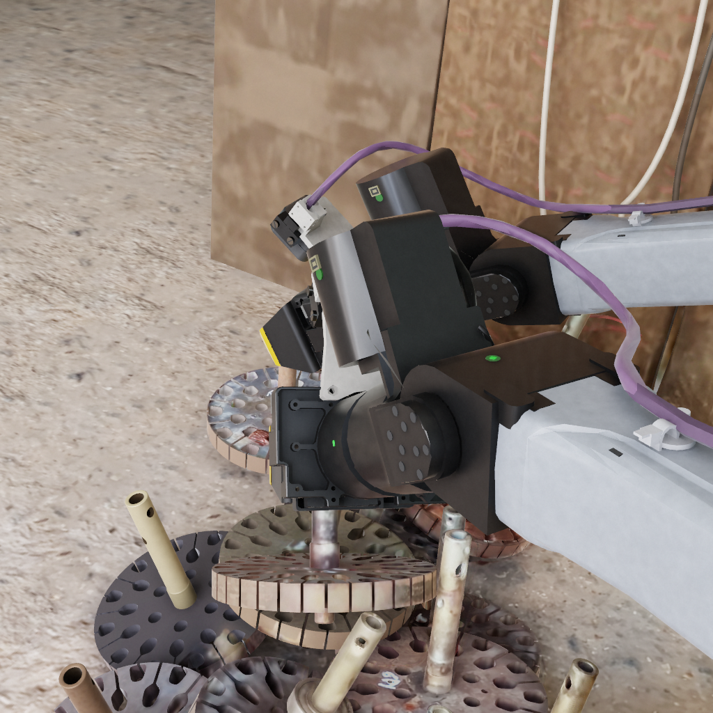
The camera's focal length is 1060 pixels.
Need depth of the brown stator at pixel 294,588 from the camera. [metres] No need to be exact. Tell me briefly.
Approximately 0.59 m.
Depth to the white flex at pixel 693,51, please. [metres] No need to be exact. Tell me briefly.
That's 0.81 m.
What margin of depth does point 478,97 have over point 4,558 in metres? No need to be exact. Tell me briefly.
I'd say 0.14 m.
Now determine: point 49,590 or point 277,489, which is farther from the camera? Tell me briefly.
The farther one is point 49,590.
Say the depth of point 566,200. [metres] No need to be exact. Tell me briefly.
Roughly 0.96 m.
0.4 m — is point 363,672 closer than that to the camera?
Nope
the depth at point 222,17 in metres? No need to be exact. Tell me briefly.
Depth: 1.07 m.
